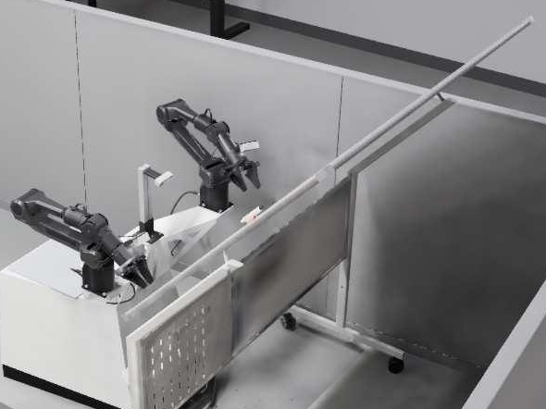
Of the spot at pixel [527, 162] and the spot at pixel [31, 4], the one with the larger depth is the spot at pixel [31, 4].
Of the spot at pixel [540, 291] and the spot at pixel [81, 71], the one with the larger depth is the spot at pixel [81, 71].
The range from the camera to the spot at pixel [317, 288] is 436 centimeters.
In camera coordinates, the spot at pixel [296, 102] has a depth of 402 centimeters.
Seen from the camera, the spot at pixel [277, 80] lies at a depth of 403 centimeters.
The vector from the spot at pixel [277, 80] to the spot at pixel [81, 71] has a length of 94 centimeters.
